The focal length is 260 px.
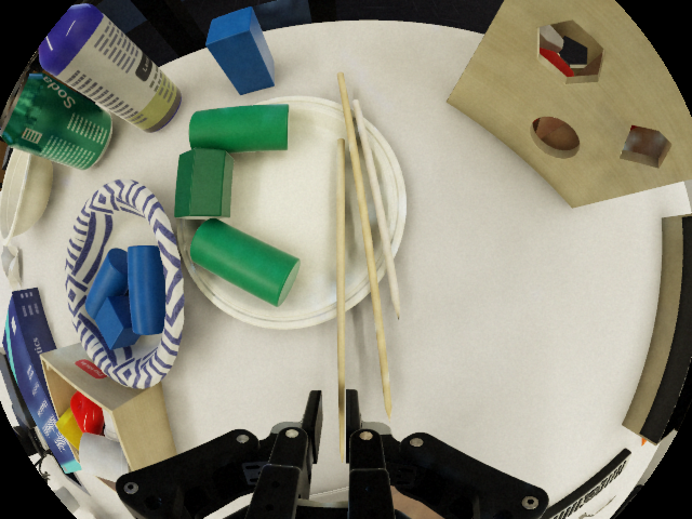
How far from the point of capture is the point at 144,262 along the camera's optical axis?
12.8 cm

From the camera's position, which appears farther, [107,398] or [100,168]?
[100,168]

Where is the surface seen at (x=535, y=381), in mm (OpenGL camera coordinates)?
(150, -96, -149)

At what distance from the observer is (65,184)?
0.16 meters

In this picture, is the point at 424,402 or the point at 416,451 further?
the point at 424,402

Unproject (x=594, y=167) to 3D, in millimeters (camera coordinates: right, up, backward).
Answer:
(155, 58, -100)

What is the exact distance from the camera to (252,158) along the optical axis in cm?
15.2

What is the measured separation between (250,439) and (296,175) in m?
0.14

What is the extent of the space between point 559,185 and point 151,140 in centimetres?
32.7

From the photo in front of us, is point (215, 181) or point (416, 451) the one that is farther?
point (215, 181)

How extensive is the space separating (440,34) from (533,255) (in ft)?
0.66

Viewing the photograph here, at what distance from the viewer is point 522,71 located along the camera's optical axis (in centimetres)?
8.7

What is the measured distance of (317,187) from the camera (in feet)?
0.49

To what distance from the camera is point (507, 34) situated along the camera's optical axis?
72 millimetres

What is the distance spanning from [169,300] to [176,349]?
30 millimetres

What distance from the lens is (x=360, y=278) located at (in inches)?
5.50

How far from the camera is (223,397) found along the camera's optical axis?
0.509 feet
